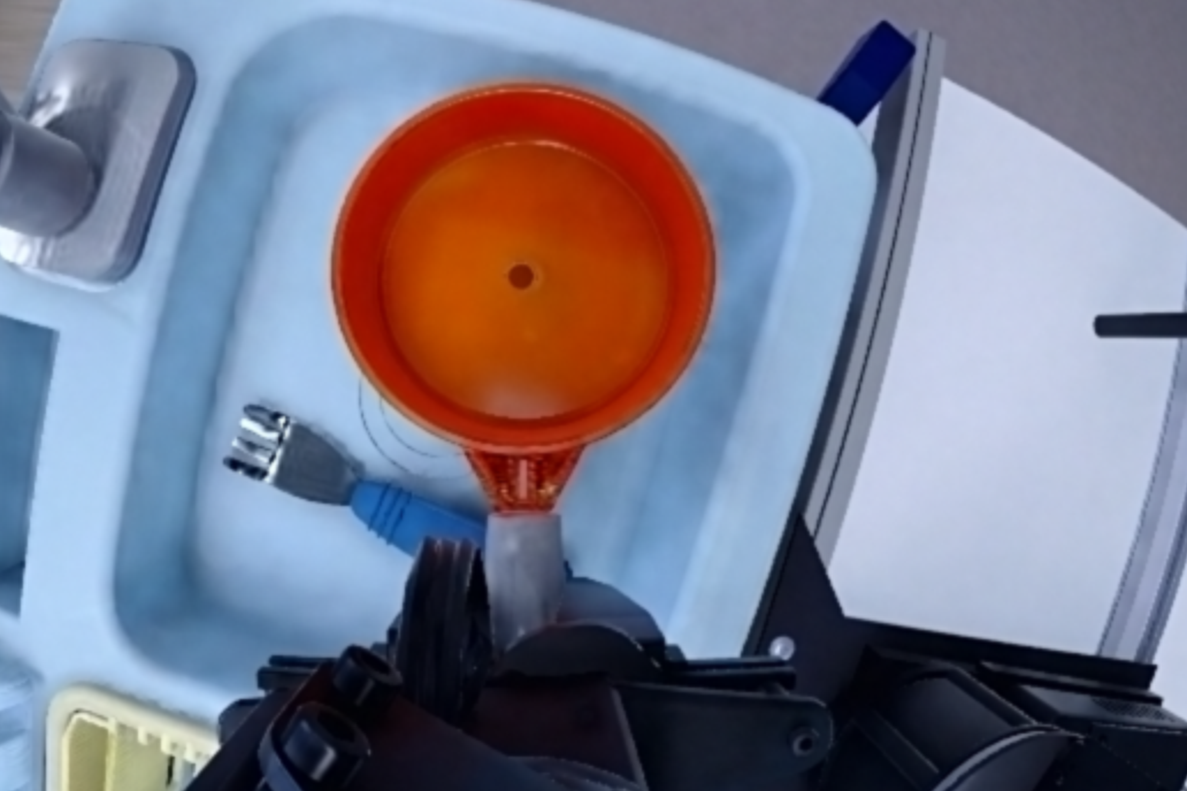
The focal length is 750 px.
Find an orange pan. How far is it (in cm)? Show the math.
Position in the image: (553, 290)
Opposite edges: (399, 411), (715, 263)
Span in pixels = √((715 − 399)² + (411 − 263)²) = 349 px
Real span ≈ 8.2 cm
Depth = focal length × real span / span in pixels = 750 × 8.2 / 349 = 17.6 cm
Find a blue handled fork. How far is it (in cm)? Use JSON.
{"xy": [410, 516], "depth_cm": 25.1}
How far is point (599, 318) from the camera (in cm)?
19.4
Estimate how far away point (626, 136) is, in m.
0.170
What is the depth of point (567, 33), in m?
0.186
